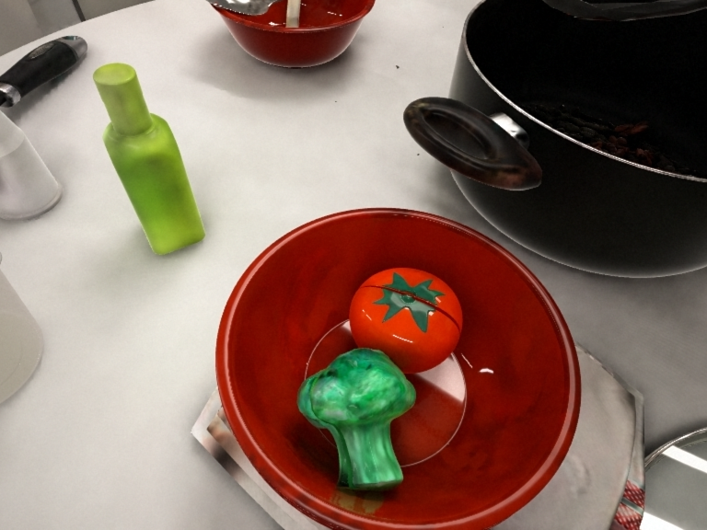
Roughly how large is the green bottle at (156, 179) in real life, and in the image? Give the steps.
Physical size ≈ 12.1 cm
Edge pixels: (106, 64), (185, 247)
Size in pixels = √((185 - 106)² + (247 - 64)²) = 199 px
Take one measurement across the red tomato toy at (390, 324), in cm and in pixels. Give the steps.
Physical size ≈ 5.5 cm
Edge pixels: (351, 302), (448, 356)
Size in pixels = √((448 - 351)² + (356 - 302)²) = 111 px
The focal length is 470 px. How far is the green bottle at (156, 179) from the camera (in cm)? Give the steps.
Depth = focal length · physical size / size in pixels = 470 · 12.1 / 199 = 28.6 cm
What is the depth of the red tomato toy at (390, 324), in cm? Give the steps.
Depth = focal length · physical size / size in pixels = 470 · 5.5 / 111 = 23.3 cm
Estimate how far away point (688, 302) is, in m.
0.32
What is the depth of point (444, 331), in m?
0.23
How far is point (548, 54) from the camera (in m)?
0.43
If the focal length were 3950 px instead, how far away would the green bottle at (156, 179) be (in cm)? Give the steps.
Depth = focal length · physical size / size in pixels = 3950 · 12.1 / 199 = 240.2 cm
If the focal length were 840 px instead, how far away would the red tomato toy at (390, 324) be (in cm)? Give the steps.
Depth = focal length · physical size / size in pixels = 840 · 5.5 / 111 = 41.6 cm
